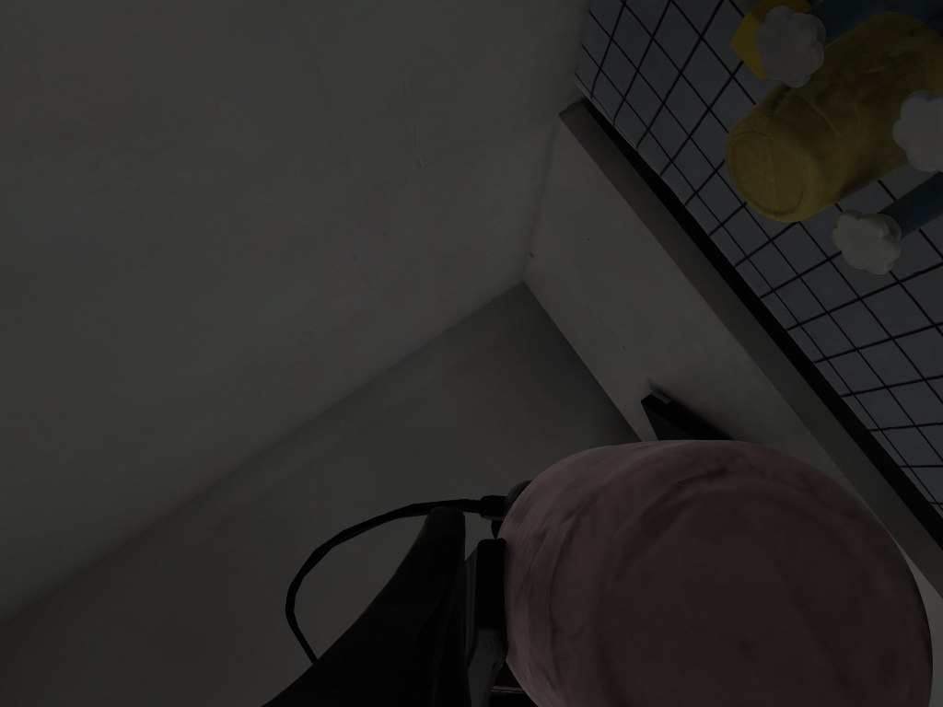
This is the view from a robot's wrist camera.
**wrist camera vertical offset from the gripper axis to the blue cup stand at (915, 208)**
Up: 1.5 in.

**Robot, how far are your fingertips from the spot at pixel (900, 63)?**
11.1 in.

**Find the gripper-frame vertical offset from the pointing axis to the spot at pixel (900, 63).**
Up: 3.8 in.

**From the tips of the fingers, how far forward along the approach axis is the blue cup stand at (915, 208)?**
7.9 in.

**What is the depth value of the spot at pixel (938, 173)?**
11.8 in.

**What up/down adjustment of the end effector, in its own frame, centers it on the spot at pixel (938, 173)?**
Up: 2.0 in.

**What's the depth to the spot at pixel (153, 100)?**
16.3 in.

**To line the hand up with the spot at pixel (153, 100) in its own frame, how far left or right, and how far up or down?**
Left: 9.7 in, up: 3.4 in.

